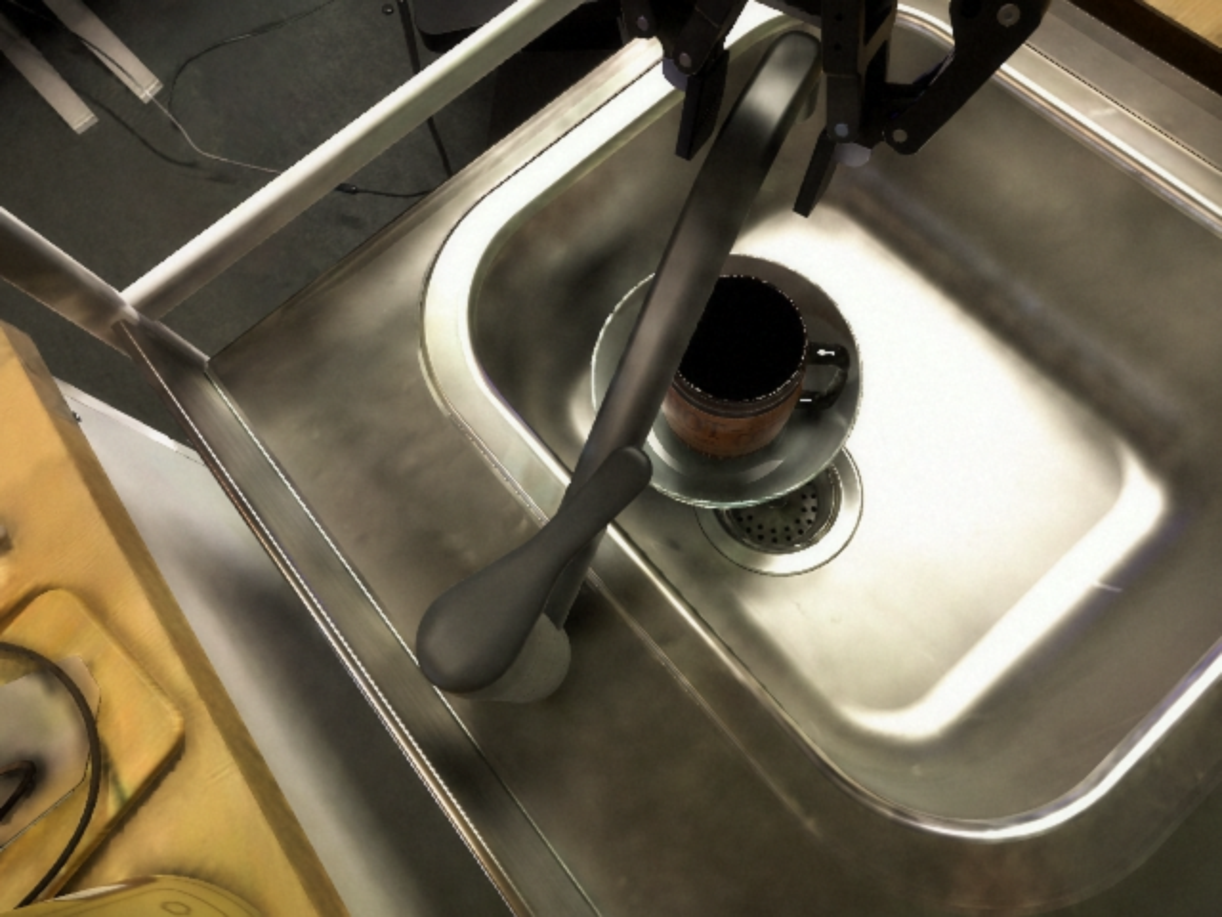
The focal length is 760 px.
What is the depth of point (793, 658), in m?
0.495
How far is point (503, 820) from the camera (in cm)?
31.7
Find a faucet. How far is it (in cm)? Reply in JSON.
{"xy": [793, 98], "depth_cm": 28.7}
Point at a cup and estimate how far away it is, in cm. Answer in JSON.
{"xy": [734, 379], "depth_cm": 55.1}
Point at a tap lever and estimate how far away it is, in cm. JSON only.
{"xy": [447, 652], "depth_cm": 27.2}
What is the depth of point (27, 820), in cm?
35.3
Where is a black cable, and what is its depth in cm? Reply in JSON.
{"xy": [92, 803], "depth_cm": 34.5}
